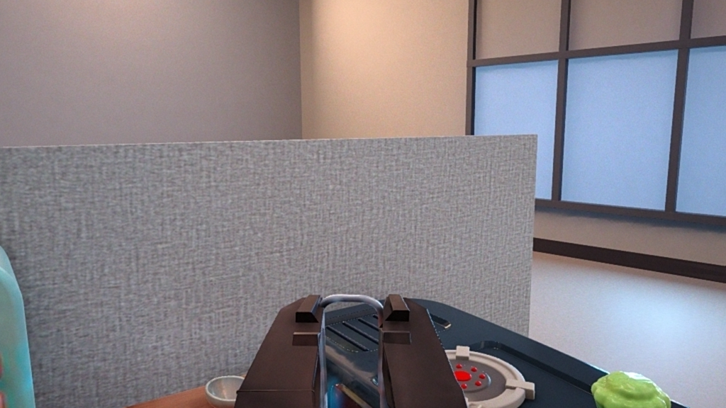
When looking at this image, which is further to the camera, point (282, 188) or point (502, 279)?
point (502, 279)

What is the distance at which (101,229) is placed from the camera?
0.383 metres

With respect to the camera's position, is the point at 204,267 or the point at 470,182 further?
the point at 470,182

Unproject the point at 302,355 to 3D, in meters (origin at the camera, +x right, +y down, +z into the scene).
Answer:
(-0.013, 0.033, 0.113)

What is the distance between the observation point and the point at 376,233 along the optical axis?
51.7 cm

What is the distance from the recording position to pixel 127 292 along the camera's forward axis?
1.308ft

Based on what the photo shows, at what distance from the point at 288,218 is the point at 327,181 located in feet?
0.165

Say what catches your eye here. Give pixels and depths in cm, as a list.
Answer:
- silver metal pot (378, 304): 12.8 cm

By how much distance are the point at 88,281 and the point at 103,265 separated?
0.049ft

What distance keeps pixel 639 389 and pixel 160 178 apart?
0.342m

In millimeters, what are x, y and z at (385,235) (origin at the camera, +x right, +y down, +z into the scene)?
(22, 32, 523)

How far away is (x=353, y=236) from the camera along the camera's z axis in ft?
1.651

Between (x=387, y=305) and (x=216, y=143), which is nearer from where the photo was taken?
(x=387, y=305)

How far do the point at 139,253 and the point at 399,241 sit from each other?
0.249 metres

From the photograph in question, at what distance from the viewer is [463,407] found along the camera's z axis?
0.101 m

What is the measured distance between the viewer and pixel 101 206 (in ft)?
1.251

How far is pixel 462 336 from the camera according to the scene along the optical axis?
1.370 ft

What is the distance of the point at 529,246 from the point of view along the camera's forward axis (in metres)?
0.645
